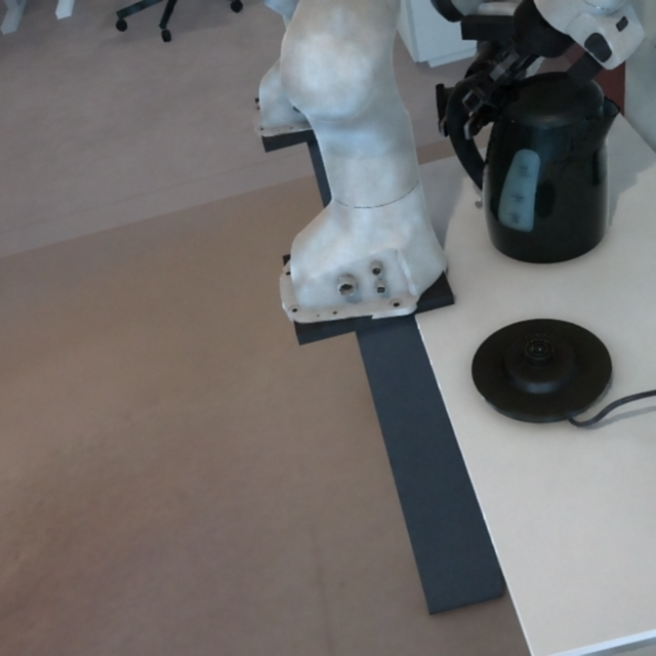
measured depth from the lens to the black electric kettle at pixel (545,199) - 1019 mm.
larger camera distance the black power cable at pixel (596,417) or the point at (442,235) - The point at (442,235).
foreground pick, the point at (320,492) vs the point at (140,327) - The point at (320,492).
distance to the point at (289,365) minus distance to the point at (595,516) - 1347 mm.
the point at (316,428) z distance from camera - 1981 mm.
